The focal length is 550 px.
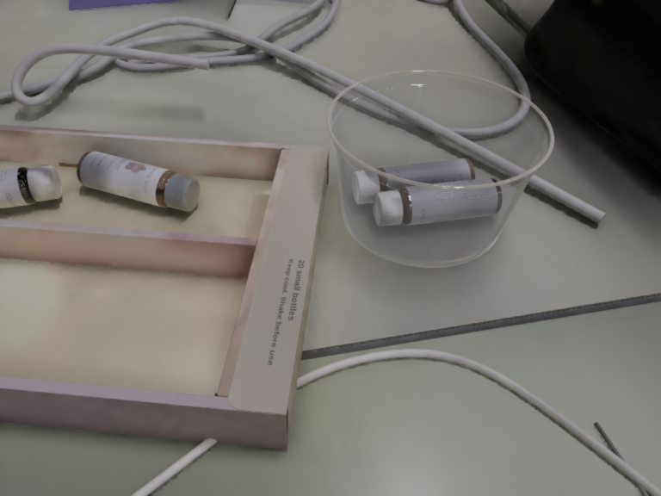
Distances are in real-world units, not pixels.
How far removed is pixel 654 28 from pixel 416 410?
0.302 meters

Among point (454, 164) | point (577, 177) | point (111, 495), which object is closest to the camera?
point (111, 495)

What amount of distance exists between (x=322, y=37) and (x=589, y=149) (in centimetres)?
27.6

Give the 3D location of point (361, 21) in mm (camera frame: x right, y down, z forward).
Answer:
(32, -236, 569)

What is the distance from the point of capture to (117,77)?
47.7 cm

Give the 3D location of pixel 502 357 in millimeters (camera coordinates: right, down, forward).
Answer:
(88, 56, 279)

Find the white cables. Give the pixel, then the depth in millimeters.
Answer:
(161, 58), 401 millimeters

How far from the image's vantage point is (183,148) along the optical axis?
14.34 inches

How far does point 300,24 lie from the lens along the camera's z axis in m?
0.562

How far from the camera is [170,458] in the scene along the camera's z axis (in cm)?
23.9

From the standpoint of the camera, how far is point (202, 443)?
239mm

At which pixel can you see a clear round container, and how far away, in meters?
(387, 207), 0.289 meters

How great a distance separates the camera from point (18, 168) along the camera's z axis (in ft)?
1.111

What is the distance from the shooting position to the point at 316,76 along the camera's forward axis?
1.528 feet

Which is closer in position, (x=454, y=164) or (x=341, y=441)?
(x=341, y=441)

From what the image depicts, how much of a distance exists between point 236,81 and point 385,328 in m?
0.286

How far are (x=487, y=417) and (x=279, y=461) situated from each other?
98 mm

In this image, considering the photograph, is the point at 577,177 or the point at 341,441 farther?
the point at 577,177

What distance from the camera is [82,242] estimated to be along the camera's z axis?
304 millimetres

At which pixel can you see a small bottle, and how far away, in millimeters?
(18, 185), 333 millimeters
